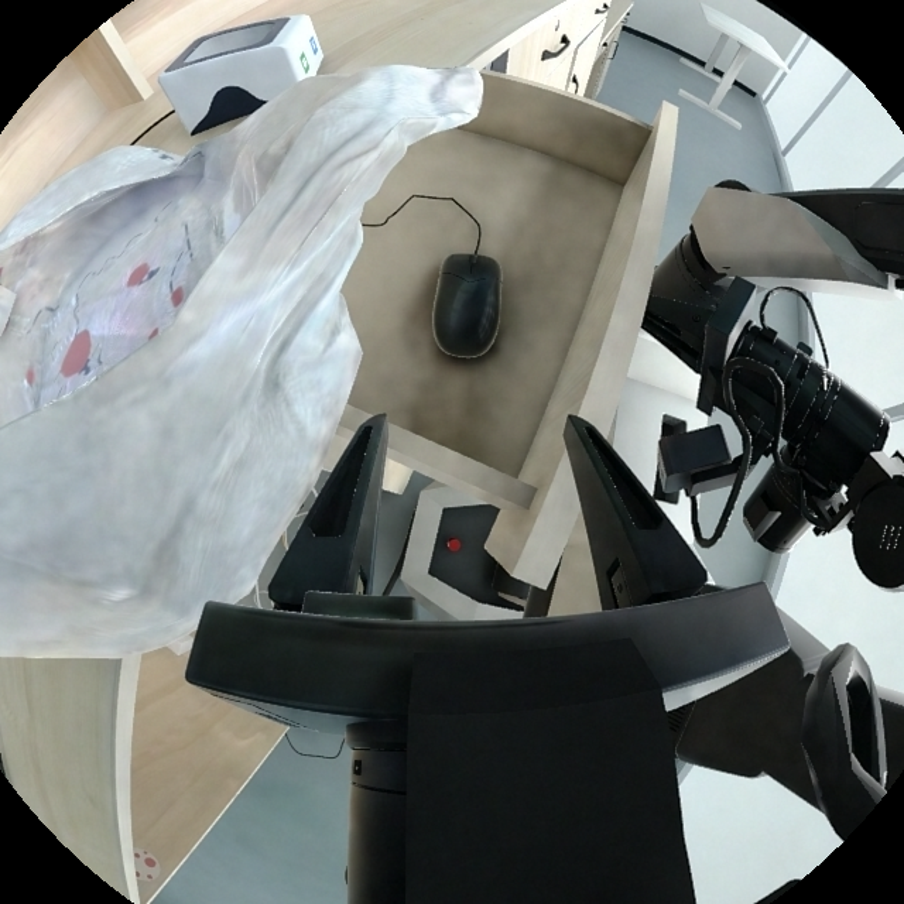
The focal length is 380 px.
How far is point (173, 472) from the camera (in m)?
0.088
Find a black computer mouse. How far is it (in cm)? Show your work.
Position in the image: (461, 276)
Edges: (433, 302), (499, 307)
Size in the image = √((499 − 433)² + (307 − 302)²) = 66 px
Actual size ≈ 5.1 cm
Depth = focal length × actual size / size in the image = 380 × 5.1 / 66 = 29.4 cm
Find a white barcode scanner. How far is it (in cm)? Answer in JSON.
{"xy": [213, 100], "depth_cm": 16.0}
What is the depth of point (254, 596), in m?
1.081
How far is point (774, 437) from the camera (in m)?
0.161
